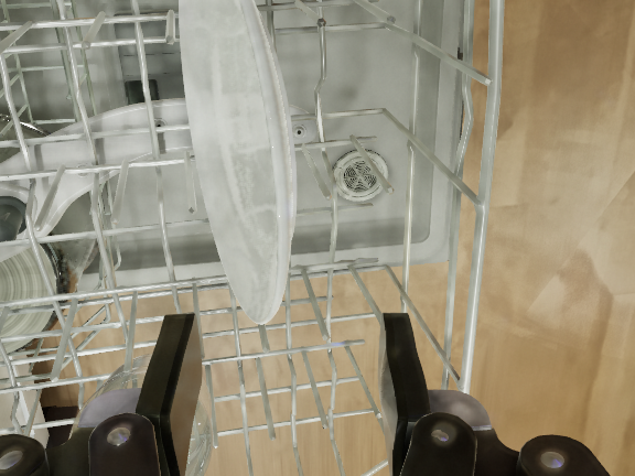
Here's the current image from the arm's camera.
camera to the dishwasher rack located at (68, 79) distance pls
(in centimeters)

60.3 centimeters

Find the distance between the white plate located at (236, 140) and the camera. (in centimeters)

35.7 centimeters

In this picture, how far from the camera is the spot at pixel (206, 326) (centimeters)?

119.9 centimeters

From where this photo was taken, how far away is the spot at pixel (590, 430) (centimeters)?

148.9 centimeters

